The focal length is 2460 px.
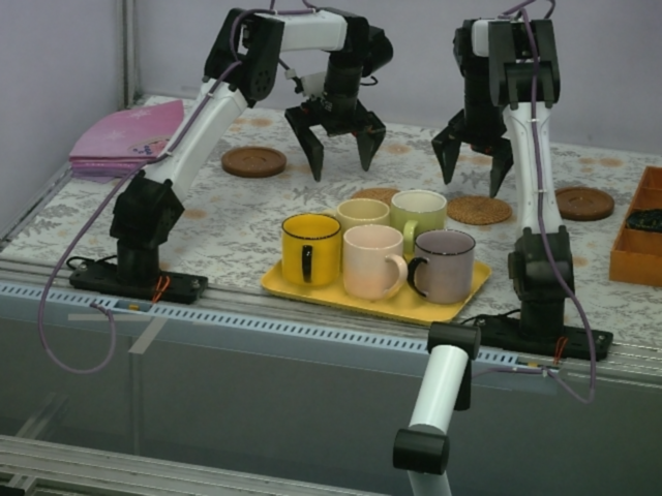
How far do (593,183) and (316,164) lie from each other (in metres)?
0.466

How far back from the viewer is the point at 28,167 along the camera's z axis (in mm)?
4032

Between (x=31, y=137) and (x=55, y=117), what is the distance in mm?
107

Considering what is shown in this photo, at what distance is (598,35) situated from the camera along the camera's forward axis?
416.0cm

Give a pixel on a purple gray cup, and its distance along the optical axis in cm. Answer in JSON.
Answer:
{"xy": [432, 275], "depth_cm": 360.4}

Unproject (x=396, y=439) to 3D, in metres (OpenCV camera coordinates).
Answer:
(0.074, 0.215, 2.755)

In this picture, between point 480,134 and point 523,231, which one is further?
point 480,134

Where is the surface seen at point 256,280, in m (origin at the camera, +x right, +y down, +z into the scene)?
(-0.113, 0.049, 3.707)

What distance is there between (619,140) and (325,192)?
21.96 inches

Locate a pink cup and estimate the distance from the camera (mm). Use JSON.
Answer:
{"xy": [362, 247], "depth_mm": 3596}

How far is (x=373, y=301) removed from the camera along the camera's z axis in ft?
11.933

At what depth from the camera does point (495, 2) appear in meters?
4.185

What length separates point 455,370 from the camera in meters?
2.830

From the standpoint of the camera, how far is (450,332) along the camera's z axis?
112.63 inches

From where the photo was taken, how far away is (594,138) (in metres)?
4.240

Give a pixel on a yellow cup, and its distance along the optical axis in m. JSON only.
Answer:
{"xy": [321, 258], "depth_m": 3.650}

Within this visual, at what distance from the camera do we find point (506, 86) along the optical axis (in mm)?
3528

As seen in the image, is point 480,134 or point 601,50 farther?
point 601,50

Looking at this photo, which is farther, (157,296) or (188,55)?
(188,55)

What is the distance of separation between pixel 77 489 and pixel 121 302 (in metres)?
0.526
